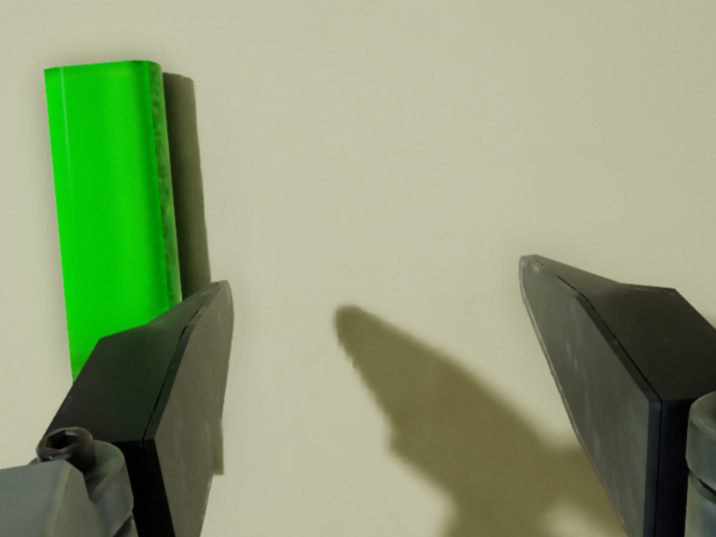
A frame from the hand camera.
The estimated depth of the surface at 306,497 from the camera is 17.2cm.
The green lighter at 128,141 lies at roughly 15.8cm from the camera.
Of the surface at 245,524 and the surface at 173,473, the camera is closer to the surface at 173,473.
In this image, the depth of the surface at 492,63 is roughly 16.9cm.
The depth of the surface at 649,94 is 16.9cm.
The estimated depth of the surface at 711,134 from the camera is 16.9cm.
